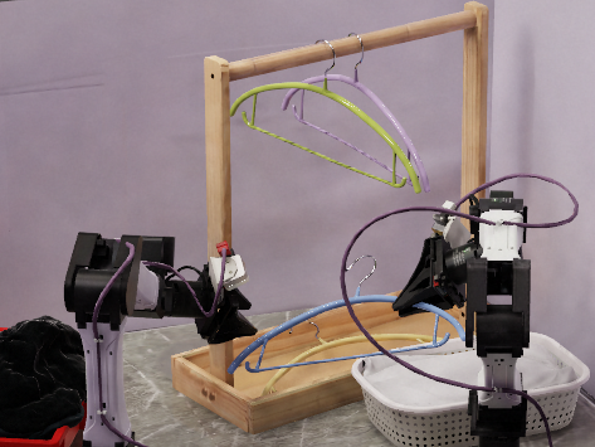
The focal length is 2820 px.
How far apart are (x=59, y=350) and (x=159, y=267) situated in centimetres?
27.7

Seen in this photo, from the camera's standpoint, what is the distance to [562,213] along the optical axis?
4.637 m

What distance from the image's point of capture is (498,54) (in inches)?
191.29

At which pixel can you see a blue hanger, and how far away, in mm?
(269, 335), 4430 mm

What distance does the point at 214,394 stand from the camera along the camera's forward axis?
453.1 centimetres

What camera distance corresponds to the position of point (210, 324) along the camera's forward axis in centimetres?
434.8

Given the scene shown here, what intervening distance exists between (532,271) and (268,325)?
1.535ft

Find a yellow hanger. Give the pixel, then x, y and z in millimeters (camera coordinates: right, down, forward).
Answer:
(313, 350), at (27, 210, 4673)

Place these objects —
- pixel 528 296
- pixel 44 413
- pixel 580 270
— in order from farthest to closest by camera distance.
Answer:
pixel 580 270 > pixel 44 413 > pixel 528 296

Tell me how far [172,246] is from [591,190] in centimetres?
70.6

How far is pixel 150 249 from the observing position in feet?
13.990

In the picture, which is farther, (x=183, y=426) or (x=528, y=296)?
(x=183, y=426)

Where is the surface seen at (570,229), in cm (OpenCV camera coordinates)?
(44.6, 1.0, 461.7)

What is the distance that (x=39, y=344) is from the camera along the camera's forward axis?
435.7 cm

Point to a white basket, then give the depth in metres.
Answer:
(448, 408), 4.338 metres

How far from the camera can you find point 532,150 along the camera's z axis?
4.733 meters

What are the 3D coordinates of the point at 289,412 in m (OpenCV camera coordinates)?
(-0.012, 0.300, 4.497)

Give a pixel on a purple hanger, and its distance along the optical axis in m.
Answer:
(415, 154), 4.432 m

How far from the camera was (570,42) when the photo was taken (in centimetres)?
454.0

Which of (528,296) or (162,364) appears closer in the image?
(528,296)

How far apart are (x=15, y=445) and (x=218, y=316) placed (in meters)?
0.365

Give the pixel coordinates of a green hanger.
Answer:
(301, 86)
